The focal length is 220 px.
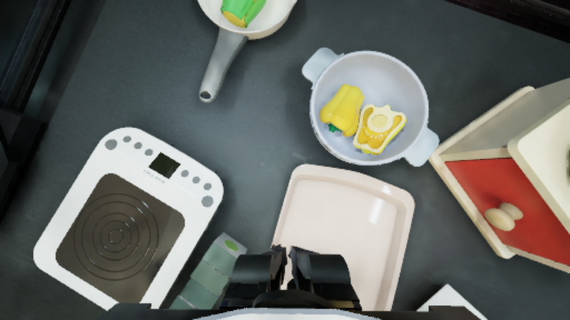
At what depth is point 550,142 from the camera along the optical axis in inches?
6.27

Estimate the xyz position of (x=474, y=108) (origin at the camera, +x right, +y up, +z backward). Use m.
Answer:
(0.237, 0.065, -0.270)

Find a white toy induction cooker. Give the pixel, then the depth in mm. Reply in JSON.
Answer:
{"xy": [164, 216], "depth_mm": 234}

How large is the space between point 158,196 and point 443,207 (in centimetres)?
33.3

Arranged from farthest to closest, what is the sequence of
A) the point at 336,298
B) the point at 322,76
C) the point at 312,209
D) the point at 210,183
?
the point at 312,209 > the point at 210,183 > the point at 322,76 > the point at 336,298

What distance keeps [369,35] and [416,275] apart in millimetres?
304

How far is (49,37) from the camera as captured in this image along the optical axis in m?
0.275

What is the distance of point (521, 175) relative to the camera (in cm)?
17.9

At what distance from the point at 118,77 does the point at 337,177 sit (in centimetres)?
30.4

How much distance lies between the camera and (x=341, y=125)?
238mm

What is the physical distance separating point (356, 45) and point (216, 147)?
0.221 m

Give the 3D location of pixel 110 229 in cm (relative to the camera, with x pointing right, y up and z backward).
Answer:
(-18.8, -7.5, -23.4)

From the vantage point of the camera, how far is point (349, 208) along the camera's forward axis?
263 millimetres

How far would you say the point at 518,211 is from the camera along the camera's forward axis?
20.1cm

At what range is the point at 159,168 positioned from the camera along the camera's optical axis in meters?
0.238

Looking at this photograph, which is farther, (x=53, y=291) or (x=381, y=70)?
(x=53, y=291)

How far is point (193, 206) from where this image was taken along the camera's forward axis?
0.768ft
